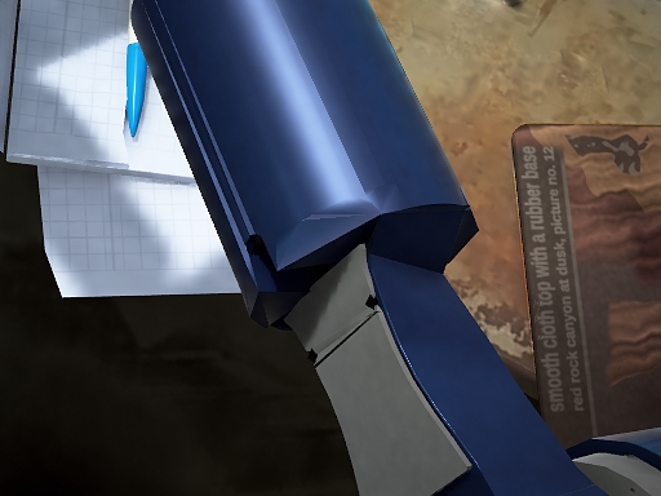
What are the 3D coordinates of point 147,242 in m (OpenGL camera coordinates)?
(-0.086, 0.003, -0.599)

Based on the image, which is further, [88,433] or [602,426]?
[88,433]

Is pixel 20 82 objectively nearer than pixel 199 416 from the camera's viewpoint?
Yes

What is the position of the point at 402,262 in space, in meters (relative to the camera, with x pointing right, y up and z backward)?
(0.017, -0.003, -0.296)

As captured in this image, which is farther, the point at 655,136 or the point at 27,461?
the point at 27,461

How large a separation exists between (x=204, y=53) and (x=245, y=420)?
3.583ft

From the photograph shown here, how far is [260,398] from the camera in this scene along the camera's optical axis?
1385 mm

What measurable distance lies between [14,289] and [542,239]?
830 millimetres

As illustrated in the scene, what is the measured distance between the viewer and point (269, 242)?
0.291 m

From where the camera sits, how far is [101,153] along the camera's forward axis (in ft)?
1.964

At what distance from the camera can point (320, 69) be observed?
0.979ft

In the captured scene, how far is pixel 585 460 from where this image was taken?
295 mm

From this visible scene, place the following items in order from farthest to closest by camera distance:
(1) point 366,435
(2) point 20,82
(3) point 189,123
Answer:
(2) point 20,82
(3) point 189,123
(1) point 366,435

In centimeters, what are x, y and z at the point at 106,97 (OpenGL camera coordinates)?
(-10.7, 7.2, -60.9)

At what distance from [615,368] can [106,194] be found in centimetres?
26.5

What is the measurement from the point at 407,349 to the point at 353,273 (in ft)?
0.072

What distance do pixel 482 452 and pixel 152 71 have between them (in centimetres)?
13.1

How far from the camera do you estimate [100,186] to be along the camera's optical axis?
603mm

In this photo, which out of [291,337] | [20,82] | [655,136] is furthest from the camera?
[291,337]

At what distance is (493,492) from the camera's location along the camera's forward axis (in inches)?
10.41

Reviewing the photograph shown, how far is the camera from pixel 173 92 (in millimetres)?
316

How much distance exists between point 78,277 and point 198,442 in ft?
2.590

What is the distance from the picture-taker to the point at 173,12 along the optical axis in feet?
1.030
